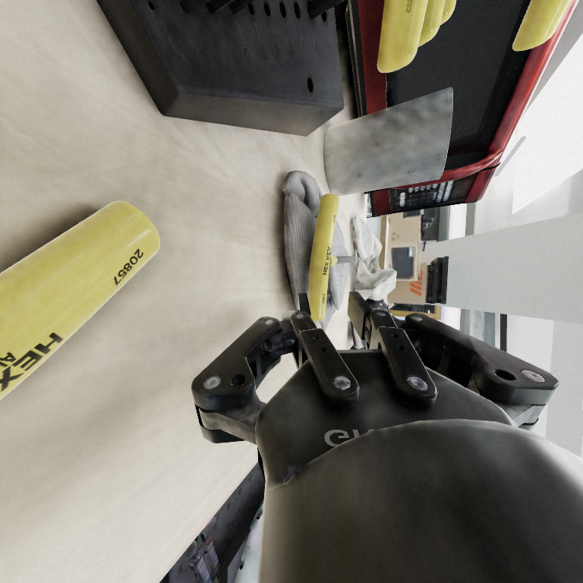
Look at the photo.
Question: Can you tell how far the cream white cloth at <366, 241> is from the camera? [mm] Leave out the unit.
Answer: 519

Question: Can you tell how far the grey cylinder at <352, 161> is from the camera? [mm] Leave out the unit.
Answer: 290

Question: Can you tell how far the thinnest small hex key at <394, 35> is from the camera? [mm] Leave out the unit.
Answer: 76

